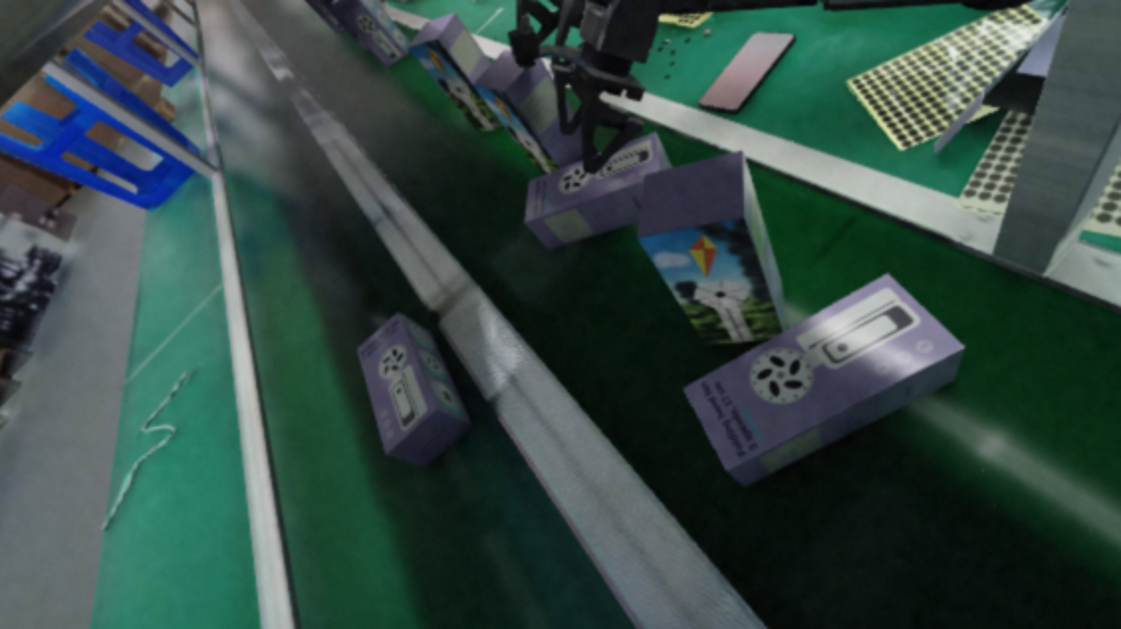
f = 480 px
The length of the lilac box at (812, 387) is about 7.6 in.
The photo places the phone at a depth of 26.0 in.
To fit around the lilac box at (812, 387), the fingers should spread 3.9 in.
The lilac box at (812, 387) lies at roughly 14.7 in from the camera.
